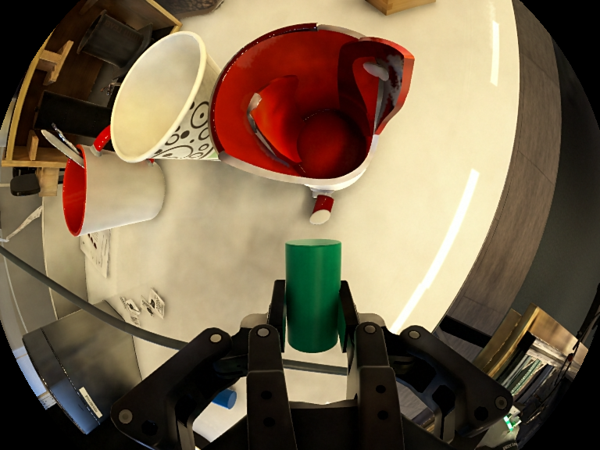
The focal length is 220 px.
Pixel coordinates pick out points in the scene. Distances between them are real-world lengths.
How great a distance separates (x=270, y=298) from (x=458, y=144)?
239mm

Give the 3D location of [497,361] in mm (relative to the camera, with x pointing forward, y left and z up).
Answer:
(264, -433, -300)

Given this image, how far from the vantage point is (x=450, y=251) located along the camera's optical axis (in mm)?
168

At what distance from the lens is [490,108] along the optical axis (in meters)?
0.139

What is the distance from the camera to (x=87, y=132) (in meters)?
0.186

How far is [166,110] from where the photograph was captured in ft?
0.466

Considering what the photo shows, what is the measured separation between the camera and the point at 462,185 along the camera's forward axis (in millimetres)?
159

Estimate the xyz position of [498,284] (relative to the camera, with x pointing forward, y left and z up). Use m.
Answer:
(0.866, -1.179, -0.354)

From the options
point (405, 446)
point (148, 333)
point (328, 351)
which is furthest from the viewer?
point (328, 351)

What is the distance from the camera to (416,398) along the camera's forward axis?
1.043 m

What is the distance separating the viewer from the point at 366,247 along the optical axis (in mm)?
185

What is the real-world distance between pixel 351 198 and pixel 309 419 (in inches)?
6.51

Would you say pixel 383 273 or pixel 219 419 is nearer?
pixel 383 273

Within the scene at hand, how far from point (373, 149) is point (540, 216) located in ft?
5.171

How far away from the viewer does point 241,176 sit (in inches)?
8.00

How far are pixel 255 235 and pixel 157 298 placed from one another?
189mm

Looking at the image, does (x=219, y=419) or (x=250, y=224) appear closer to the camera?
(x=250, y=224)

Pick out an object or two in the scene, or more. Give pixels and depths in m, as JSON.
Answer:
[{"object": "green cylinder", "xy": [316, 255], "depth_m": 0.100}, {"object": "red white mug", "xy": [235, 145], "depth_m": 0.098}, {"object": "grey cord", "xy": [120, 324], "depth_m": 0.115}]
